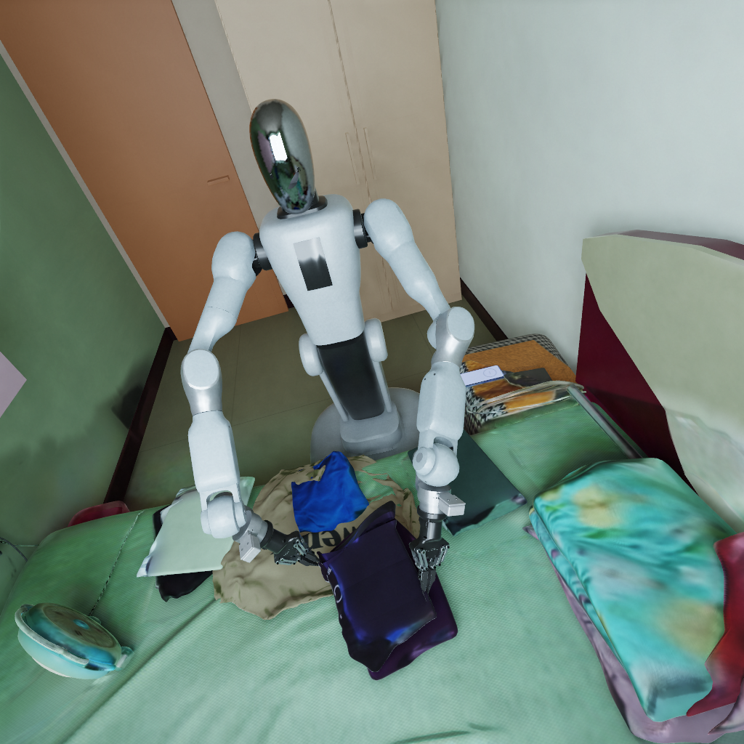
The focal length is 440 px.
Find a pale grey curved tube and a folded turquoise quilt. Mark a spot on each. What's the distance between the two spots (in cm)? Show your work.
Pale grey curved tube: pixel (560, 382), depth ≈ 152.8 cm
Folded turquoise quilt: pixel (617, 540), depth ≈ 98.8 cm
Difference across the image ≈ 35.4 cm
Depth difference = 152.8 - 98.8 = 54.0 cm
Distance = √(difference across the image² + depth difference²) = √(35.4² + 54.0²) = 64.6 cm
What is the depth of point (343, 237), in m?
1.151
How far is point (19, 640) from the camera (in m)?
1.013
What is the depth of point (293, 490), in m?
1.451
